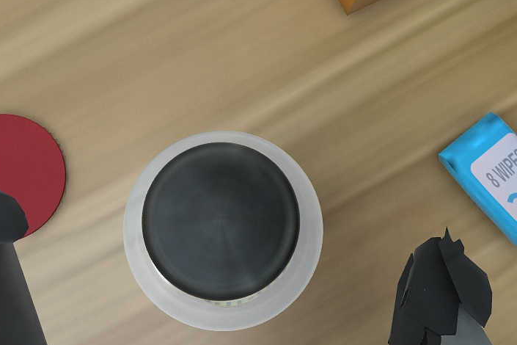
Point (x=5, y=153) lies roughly 279 mm from the fingertips.
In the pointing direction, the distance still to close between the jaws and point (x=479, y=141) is 198 mm.
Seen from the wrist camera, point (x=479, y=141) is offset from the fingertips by 175 mm to the right.
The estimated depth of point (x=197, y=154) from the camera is 127 mm.
